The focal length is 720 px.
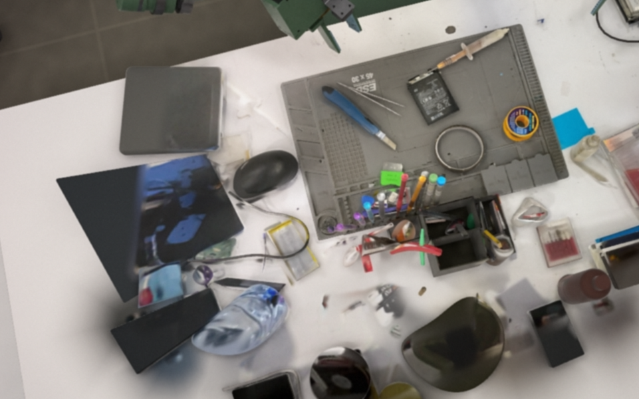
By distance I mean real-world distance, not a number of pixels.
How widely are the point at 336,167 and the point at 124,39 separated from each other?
1135 millimetres

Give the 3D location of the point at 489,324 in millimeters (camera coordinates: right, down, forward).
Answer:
(285, 210, 1206)

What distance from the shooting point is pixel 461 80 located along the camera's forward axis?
1299mm

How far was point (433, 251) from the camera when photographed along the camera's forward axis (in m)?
1.126

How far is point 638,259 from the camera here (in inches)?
45.76

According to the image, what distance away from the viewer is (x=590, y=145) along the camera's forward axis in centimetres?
118.5

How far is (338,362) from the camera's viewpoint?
117.8 centimetres

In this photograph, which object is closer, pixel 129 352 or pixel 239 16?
pixel 129 352

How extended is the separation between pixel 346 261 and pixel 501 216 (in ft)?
0.895

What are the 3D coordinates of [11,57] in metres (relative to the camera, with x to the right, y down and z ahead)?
(-0.913, -0.421, 2.151)

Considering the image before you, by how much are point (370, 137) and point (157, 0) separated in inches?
16.81

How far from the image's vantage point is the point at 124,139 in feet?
4.228

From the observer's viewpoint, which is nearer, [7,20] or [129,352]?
[129,352]

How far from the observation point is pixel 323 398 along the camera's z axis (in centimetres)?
115.2

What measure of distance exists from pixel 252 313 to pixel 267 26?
1149 millimetres

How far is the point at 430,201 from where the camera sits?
1.203m
